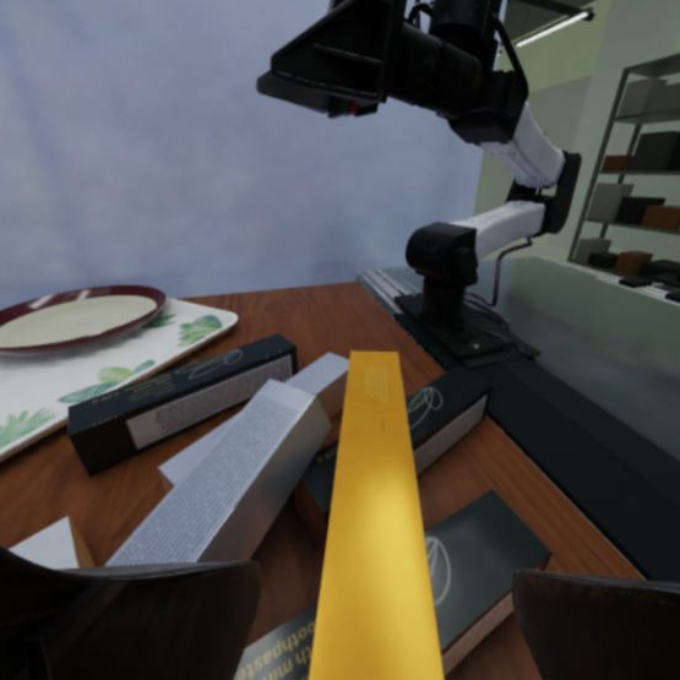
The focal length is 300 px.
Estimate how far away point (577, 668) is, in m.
0.061
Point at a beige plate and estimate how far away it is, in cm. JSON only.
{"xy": [65, 320], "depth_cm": 43.7}
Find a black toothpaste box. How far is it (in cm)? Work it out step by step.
Location: (190, 395)
Opposite edges: (172, 370), (199, 426)
Apparent span = √((199 - 172)² + (426 - 370)²) = 62 px
True span ≈ 5.7 cm
Distance = focal length × true span / apparent span = 300 × 5.7 / 62 = 27.6 cm
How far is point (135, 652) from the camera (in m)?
0.043
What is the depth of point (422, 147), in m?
0.654
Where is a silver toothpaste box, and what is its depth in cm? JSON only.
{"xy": [215, 528], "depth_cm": 13.8}
